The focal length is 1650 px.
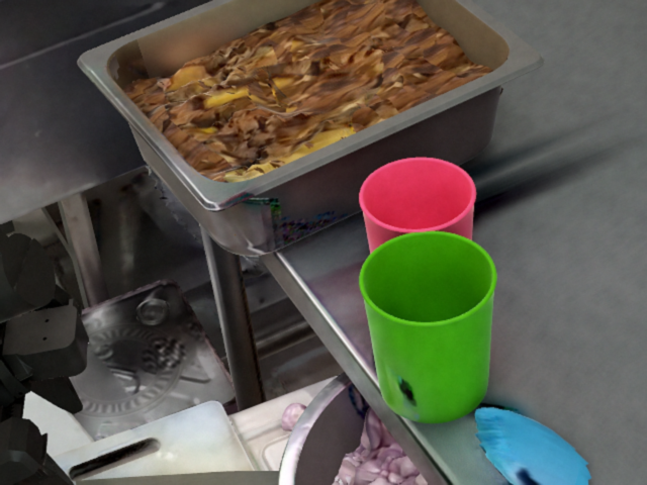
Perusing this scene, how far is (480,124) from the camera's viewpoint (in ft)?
4.63

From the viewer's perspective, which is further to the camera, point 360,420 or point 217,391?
point 217,391

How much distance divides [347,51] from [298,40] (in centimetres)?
4.6

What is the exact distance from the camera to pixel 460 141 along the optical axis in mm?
1411

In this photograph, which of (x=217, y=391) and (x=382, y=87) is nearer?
(x=382, y=87)

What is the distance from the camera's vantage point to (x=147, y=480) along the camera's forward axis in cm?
144.0

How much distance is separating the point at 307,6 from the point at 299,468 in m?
0.46

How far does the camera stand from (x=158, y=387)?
1.95m

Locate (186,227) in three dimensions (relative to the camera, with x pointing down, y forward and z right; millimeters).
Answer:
(-21, 2330, -194)

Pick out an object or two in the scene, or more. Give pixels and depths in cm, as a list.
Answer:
- steel food pan (305, 207): 135.4 cm
- white cutting board (194, 451): 147.0 cm
- green container (444, 383): 119.3 cm
- pink container (390, 214): 130.2 cm

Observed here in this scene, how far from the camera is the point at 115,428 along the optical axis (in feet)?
6.25

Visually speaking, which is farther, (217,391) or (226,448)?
(217,391)

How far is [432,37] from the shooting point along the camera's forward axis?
1479 millimetres

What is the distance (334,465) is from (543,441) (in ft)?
0.72

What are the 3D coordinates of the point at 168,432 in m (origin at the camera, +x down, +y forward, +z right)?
(0.172, 1.489, -0.140)

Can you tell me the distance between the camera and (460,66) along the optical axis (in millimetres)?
1452

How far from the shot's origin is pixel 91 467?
4.847 ft

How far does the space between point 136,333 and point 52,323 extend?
76.0cm
